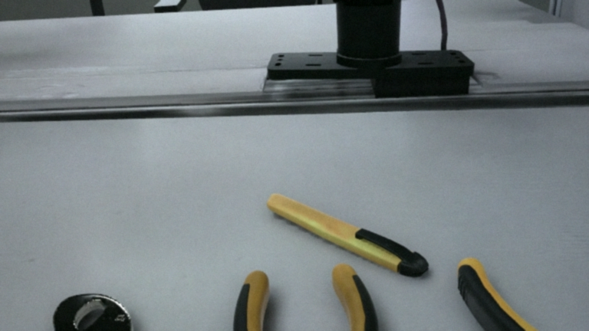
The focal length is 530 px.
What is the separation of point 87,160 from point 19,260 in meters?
0.130

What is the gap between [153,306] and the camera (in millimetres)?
239

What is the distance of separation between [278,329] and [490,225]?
0.134m

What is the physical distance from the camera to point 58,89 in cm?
55.6

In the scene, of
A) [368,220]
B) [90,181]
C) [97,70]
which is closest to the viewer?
[368,220]

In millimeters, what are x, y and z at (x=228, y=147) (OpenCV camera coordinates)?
(-50, -14, 404)

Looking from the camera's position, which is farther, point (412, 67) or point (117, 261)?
point (412, 67)

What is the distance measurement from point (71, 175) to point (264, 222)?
0.161 meters

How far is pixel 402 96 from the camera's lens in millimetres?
517

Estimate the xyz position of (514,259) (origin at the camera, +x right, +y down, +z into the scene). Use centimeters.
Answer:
(10.7, 4.6, 25.6)

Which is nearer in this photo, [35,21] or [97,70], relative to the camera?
[97,70]

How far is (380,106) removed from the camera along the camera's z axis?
0.504 meters

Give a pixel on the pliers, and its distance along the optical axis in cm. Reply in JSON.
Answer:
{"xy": [495, 315], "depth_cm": 20.1}

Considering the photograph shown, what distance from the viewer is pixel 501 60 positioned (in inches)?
22.09

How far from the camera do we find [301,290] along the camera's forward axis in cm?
24.4

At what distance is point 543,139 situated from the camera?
15.09 inches

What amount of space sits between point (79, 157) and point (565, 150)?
0.354 meters

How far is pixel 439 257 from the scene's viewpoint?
0.261 metres
